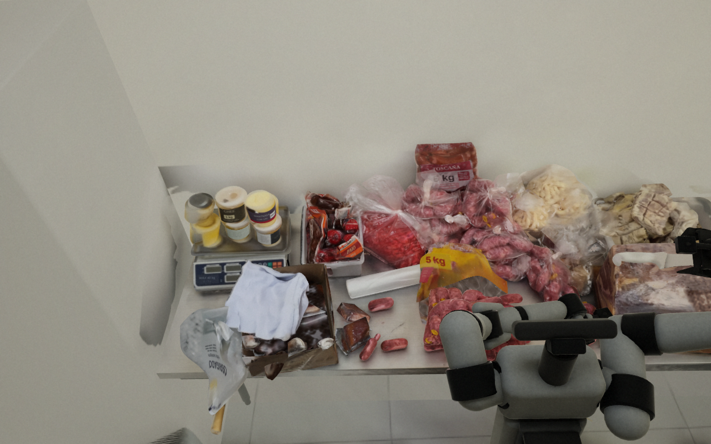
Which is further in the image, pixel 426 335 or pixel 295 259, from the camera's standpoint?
pixel 295 259

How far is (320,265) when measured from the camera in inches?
67.01

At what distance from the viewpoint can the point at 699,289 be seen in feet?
4.995

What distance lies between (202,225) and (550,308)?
1.154m

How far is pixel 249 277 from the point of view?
5.470 ft

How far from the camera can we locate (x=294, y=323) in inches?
62.49

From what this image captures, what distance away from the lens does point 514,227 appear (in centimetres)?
177.3

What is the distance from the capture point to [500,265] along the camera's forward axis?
72.42 inches

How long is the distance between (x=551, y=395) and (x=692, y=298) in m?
0.764

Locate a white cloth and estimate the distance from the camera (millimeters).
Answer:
(255, 298), 1628 millimeters

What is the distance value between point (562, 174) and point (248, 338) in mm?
1210

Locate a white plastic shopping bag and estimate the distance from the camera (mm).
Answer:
(205, 328), 1530 mm

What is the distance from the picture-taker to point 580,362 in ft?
3.485

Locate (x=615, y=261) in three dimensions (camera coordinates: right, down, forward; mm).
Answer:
(766, 115, 1592)

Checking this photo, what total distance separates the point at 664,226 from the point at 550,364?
1069 millimetres

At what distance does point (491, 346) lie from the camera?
1327 millimetres

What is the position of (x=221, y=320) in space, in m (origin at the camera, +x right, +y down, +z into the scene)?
(-0.390, 0.287, 1.574)

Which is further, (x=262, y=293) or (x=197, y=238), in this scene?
(x=197, y=238)

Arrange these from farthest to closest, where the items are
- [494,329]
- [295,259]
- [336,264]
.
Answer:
[295,259] → [336,264] → [494,329]
